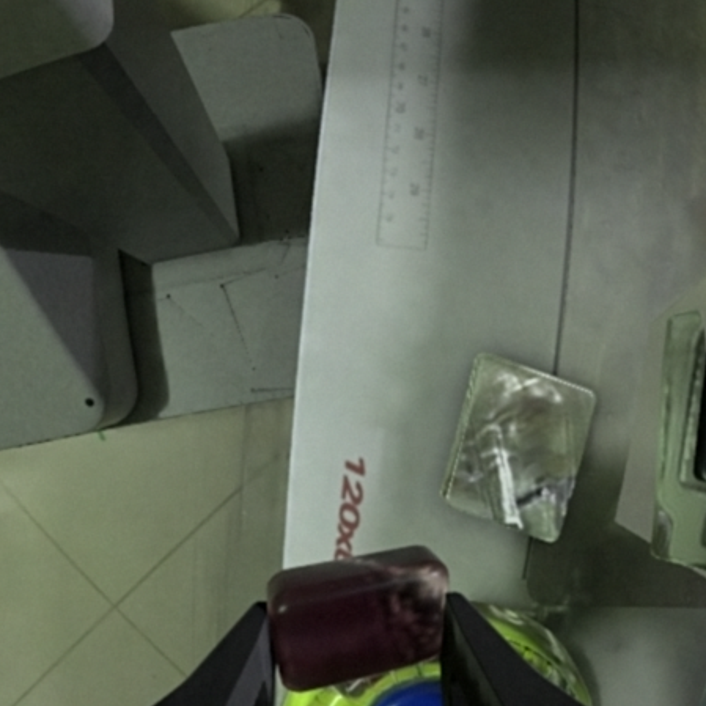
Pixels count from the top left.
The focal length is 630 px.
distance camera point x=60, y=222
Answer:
Around 595 mm.
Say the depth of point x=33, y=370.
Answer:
Around 583 mm.
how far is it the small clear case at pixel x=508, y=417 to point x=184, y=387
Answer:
Around 558 mm.
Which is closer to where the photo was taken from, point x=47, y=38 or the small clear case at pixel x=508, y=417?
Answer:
Point x=47, y=38.
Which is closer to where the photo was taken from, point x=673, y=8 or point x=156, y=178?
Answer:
Point x=673, y=8.
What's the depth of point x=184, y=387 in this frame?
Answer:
Around 741 mm.
